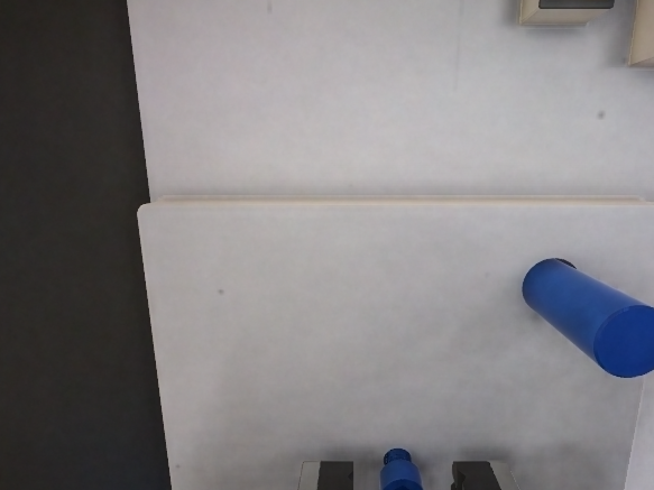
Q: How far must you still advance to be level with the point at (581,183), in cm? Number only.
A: 2.4
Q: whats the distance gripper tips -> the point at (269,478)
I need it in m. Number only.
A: 0.044
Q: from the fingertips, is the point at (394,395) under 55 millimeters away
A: yes
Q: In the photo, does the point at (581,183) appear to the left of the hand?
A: no
